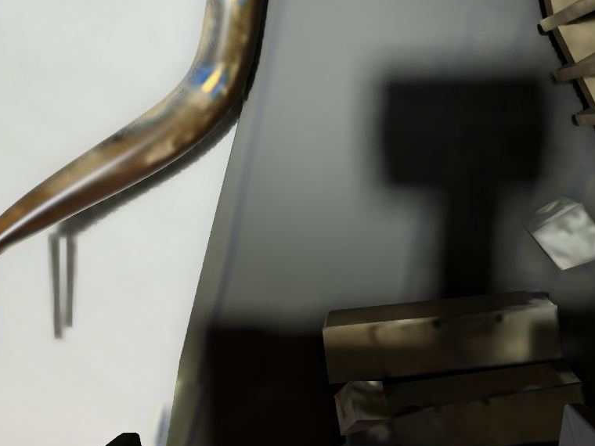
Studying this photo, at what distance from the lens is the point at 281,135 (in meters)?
0.174

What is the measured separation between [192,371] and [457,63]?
0.125 m

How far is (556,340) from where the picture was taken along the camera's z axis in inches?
6.28

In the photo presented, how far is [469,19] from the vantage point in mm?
159

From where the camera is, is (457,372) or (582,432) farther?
(457,372)

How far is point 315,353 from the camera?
0.618 ft

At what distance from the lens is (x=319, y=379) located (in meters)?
0.190

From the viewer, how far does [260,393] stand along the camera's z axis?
7.64 inches

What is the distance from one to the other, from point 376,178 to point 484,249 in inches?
1.53

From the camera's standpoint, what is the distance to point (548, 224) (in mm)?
156

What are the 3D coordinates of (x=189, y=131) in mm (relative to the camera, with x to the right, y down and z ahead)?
(-28, -24, 158)

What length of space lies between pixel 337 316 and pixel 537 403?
0.204 feet

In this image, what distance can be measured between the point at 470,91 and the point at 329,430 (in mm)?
115

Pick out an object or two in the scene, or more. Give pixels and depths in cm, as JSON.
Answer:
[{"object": "bent metal rod", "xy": [116, 167], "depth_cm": 15.4}, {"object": "long tan block", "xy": [377, 355], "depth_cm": 16.8}]

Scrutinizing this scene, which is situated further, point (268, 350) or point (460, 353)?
point (268, 350)

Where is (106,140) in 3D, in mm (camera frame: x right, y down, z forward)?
(-48, -21, 157)

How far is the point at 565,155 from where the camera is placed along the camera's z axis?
0.164 meters
